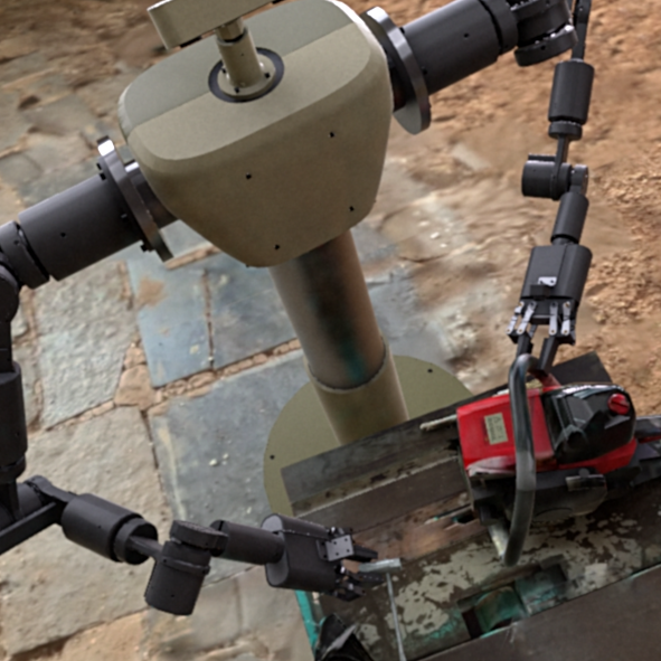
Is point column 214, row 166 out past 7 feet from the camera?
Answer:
no
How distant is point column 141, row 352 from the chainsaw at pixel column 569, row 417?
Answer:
around 6.2 feet
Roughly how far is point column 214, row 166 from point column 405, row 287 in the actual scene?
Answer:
around 6.0 feet
